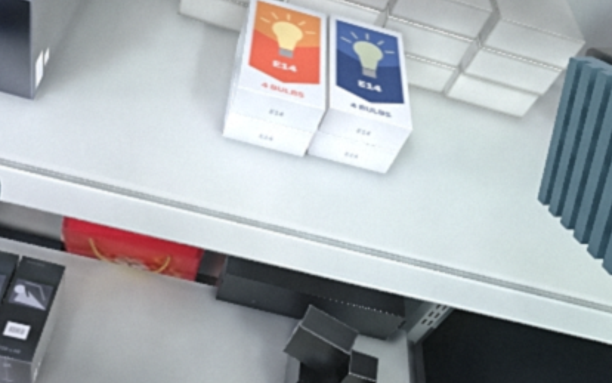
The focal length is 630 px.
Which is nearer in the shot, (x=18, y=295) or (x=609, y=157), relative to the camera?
(x=609, y=157)

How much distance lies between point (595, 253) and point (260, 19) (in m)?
0.571

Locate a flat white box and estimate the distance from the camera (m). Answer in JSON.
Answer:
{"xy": [528, 82], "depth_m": 0.728}

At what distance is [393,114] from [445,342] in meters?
0.894

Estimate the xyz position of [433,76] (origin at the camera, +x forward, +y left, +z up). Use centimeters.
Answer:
(73.1, -13.7, 12.4)

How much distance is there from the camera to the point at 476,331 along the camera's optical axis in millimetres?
1263

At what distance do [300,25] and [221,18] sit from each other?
103 millimetres

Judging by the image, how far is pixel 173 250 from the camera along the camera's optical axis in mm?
1164

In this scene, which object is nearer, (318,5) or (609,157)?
(609,157)

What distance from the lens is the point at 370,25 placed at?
68.1 centimetres

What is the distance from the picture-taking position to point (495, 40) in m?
0.691

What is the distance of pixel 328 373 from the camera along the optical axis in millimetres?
1051

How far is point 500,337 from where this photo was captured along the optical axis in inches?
46.53

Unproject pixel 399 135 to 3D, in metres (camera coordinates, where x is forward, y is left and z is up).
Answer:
(0.591, -0.083, 0.049)

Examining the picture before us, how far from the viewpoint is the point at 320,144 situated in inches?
23.64

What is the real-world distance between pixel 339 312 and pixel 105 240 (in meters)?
0.461

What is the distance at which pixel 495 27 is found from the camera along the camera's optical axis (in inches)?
26.78
